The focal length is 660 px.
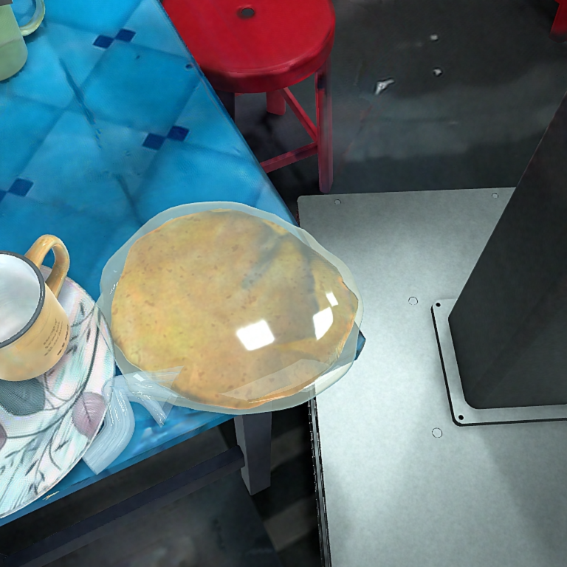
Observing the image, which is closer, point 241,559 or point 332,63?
point 241,559

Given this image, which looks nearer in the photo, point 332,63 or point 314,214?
point 314,214

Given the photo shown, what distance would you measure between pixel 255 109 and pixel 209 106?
94.6 cm

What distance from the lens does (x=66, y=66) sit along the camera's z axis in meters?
0.746

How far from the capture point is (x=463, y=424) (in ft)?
2.720

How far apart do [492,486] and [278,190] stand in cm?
89.3

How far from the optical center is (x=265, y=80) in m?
1.125

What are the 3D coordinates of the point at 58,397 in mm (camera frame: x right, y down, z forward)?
(-186, 94, 549)

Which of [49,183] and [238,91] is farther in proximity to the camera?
[238,91]

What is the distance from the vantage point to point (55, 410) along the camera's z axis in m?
0.543

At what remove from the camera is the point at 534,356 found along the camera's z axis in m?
0.693

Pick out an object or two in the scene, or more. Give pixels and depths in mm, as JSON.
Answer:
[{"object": "round tan package", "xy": [224, 311], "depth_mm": 562}]

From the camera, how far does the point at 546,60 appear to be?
1743mm

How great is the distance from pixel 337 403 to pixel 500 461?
0.210 m

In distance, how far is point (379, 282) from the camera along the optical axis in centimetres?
93.6

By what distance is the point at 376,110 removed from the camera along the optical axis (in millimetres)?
1644

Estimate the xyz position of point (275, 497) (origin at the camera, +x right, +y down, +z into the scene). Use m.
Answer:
(-0.014, 0.384, 1.189)

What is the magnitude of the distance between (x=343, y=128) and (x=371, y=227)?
2.280ft
